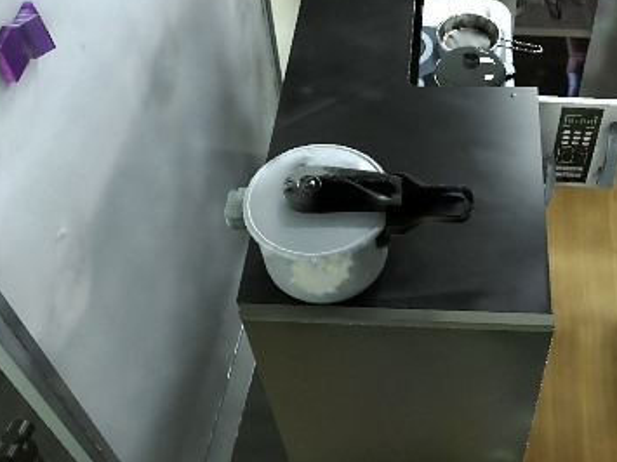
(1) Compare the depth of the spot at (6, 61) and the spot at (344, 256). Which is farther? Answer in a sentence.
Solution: Of the spot at (6, 61) and the spot at (344, 256), the one farther from the camera is the spot at (6, 61).
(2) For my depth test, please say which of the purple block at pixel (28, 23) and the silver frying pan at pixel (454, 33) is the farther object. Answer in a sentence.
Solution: Comparing the silver frying pan at pixel (454, 33) and the purple block at pixel (28, 23), the more distant object is the silver frying pan.
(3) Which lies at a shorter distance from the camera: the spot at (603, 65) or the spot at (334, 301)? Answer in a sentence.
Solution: In this photo, of the spot at (603, 65) and the spot at (334, 301), the one closer to the camera is the spot at (334, 301).
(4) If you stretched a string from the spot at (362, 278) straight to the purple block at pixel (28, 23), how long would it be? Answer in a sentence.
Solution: The distance separating the spot at (362, 278) and the purple block at pixel (28, 23) is roughly 44.2 cm.
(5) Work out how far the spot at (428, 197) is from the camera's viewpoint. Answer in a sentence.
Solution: The depth of the spot at (428, 197) is 70.6 cm.
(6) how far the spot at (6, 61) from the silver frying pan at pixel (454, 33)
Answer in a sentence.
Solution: The spot at (6, 61) and the silver frying pan at pixel (454, 33) are 91.2 cm apart.
